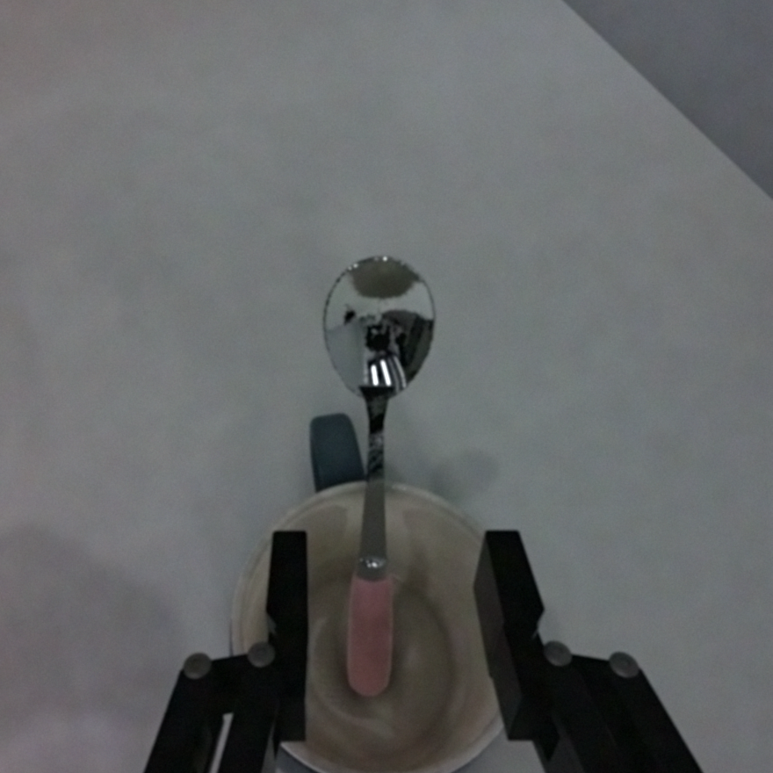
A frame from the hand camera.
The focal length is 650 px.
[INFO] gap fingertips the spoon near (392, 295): 0.07 m
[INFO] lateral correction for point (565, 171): right
